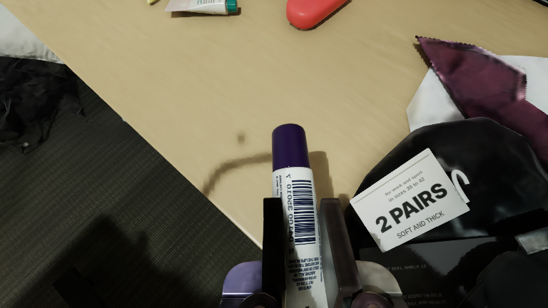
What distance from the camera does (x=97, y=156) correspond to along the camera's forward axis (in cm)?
102.8

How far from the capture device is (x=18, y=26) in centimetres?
92.0

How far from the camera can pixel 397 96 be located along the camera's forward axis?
0.723ft

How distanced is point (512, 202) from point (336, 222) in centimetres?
13.8

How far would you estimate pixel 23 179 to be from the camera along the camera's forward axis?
1.001m

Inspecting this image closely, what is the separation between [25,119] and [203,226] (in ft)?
2.959

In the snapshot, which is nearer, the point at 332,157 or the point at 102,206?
the point at 332,157

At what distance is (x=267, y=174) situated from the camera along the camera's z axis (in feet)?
0.652

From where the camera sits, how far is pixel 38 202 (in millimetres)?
968

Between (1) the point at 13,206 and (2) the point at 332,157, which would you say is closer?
(2) the point at 332,157

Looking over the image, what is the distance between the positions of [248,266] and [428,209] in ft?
0.391

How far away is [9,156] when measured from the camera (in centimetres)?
103.6

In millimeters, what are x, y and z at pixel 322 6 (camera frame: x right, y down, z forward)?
(44, -134, 234)

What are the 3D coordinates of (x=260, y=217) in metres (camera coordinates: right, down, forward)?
(-0.010, 0.047, 0.187)

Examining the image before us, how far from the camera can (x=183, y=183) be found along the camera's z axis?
0.983m

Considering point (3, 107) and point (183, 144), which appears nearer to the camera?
point (183, 144)

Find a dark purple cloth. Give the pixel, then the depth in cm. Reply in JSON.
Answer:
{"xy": [474, 84], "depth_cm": 19.9}

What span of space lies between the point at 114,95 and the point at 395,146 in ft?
0.791
